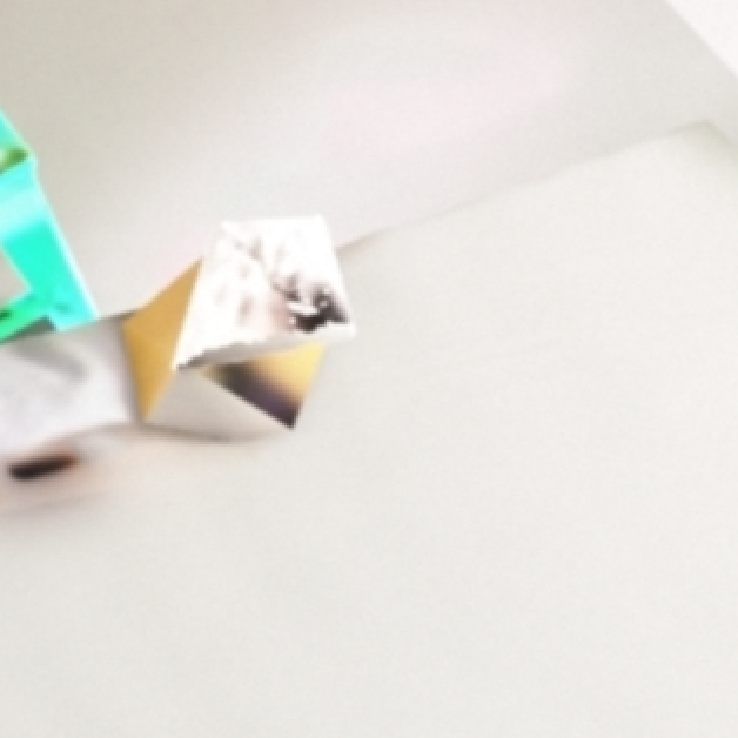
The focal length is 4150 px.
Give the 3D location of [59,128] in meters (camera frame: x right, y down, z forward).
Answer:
(-0.305, -0.238, 4.089)

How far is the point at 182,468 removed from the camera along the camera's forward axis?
3274 millimetres

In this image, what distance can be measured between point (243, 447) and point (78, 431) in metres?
0.132

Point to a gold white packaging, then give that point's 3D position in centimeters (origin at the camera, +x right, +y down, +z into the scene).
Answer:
(222,309), at (-11.4, -4.7, 322.5)

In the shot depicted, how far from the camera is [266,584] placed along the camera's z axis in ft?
10.549

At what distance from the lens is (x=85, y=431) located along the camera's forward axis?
329.5 centimetres

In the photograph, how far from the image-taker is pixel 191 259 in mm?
3999

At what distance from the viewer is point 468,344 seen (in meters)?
3.331

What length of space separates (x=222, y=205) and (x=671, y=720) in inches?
41.49

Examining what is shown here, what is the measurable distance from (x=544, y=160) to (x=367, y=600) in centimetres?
94.6

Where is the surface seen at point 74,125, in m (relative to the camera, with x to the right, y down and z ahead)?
(-0.292, -0.240, 4.090)

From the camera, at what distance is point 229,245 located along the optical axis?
3269 mm

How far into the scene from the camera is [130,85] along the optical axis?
4.115 metres

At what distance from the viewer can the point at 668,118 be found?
4.078 m

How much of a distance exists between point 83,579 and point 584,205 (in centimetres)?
52.9

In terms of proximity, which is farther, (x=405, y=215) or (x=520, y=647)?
(x=405, y=215)

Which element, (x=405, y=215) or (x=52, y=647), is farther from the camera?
(x=405, y=215)

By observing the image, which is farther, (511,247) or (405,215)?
(405,215)
